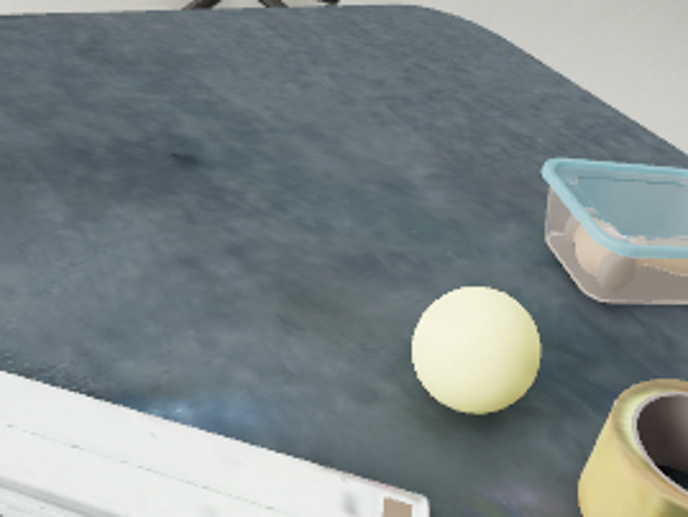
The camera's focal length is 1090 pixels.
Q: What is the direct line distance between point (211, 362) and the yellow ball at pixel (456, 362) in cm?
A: ~14 cm.
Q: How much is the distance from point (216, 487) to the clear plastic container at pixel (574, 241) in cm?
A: ~36 cm.
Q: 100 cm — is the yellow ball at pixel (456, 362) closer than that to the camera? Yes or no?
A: Yes.
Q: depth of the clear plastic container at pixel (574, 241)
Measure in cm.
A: ~77 cm.
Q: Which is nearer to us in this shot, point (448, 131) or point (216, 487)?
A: Point (216, 487).
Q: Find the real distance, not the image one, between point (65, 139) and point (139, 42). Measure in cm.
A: ~19 cm.
